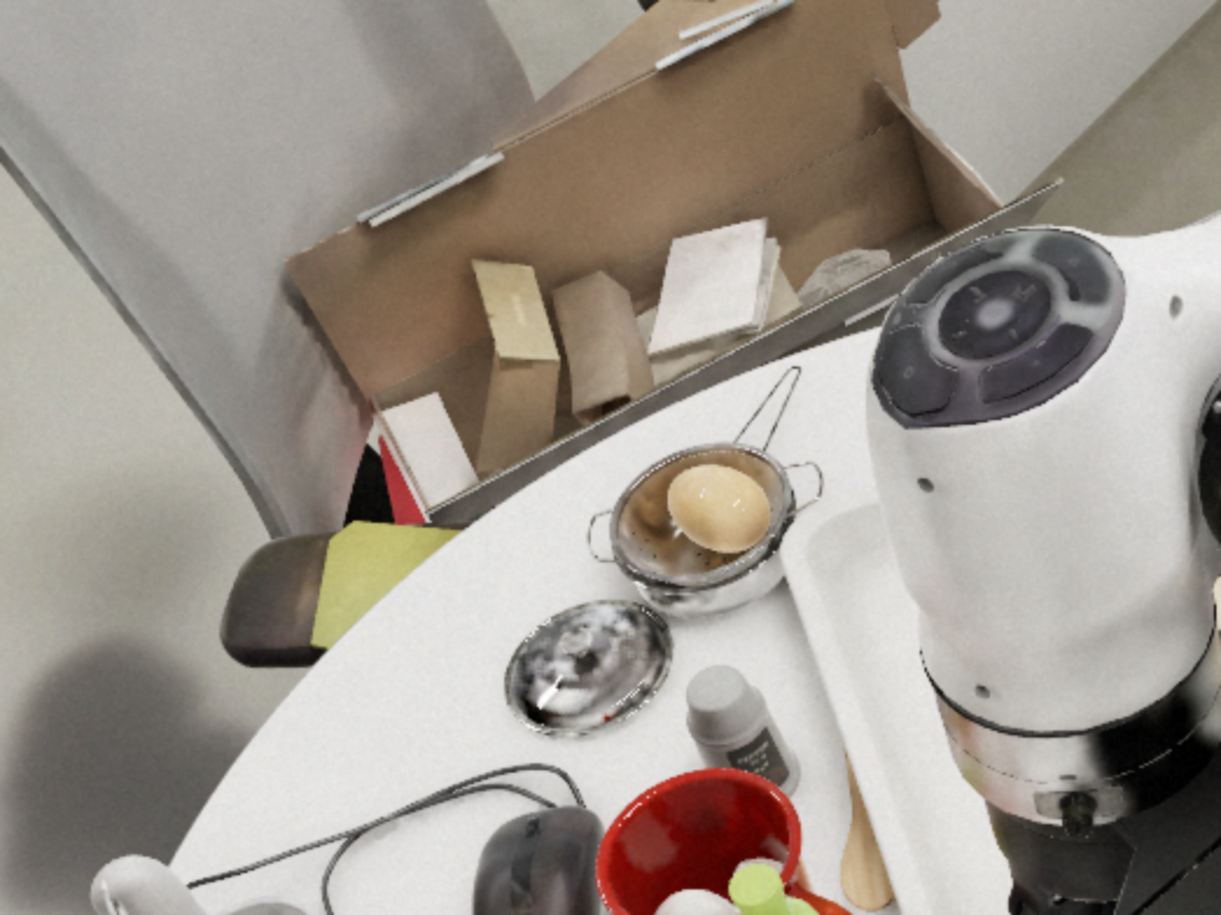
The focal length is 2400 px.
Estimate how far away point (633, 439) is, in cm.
135.6
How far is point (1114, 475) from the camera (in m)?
0.65
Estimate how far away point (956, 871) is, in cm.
107.2
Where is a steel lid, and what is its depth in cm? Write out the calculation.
Location: (580, 659)
Edge pixels: (509, 707), (668, 628)
Size in the image = √((668 - 509)² + (707 - 628)²) = 178 px
Physical size ≈ 9.2 cm
Depth = focal length · physical size / size in the image = 2400 · 9.2 / 178 = 124.0 cm
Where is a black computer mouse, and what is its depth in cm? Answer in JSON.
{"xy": [540, 895], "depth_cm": 110.7}
